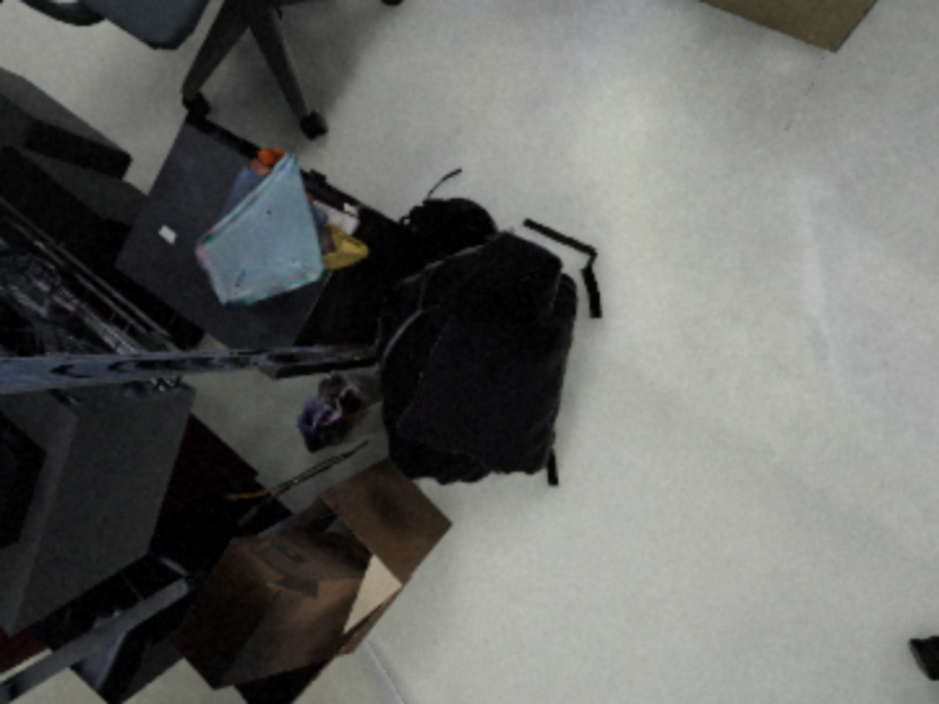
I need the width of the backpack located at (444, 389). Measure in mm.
357 millimeters
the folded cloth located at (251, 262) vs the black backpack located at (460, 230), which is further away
the black backpack
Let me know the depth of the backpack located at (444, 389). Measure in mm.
884 millimeters
